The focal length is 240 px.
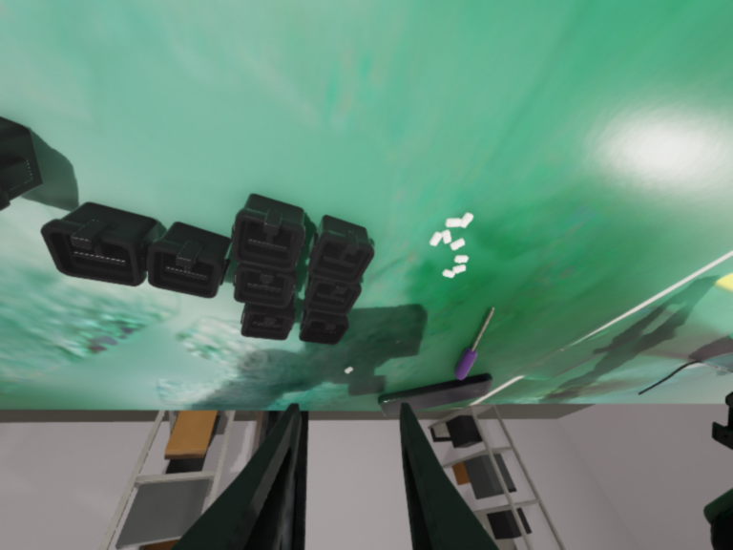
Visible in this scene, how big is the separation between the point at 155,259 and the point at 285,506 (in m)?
0.118

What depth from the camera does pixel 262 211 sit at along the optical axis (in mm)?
110

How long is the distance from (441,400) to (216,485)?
175.5 cm

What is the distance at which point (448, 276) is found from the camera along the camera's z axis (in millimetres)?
176

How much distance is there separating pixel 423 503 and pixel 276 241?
11.5 centimetres

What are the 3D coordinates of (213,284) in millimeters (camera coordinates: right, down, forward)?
(-83, 5, 129)

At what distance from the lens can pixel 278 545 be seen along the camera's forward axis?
8.4 centimetres

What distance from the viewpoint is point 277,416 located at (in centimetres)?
53.1

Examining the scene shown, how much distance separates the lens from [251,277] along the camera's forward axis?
0.135m

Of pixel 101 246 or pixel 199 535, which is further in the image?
pixel 101 246

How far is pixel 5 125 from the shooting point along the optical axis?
0.085 metres

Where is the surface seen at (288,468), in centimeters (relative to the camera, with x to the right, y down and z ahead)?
(-3.0, 7.5, 9.3)

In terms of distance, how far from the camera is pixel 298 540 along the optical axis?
0.405 m

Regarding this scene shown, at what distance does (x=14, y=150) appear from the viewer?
0.087 m

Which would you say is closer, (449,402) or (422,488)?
(422,488)

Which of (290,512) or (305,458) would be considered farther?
(305,458)

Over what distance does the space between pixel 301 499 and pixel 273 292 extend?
507mm
